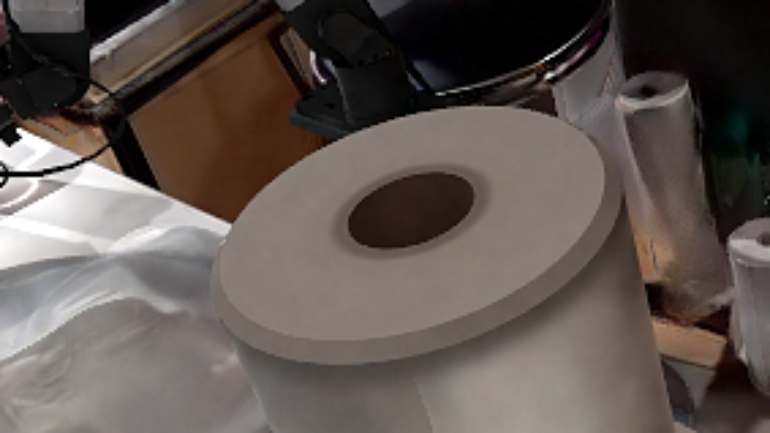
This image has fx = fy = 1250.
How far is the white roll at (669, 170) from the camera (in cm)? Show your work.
Real size: about 36.6 cm
Edges: (649, 71), (692, 282)
Size in pixels = sqrt((692 - 649)^2 + (282 - 71)^2) = 215 px
Depth = focal length * real size / size in pixels = 1250 * 36.6 / 215 = 212.8 cm
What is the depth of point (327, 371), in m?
0.301
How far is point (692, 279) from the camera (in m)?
2.077
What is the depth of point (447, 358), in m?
0.298
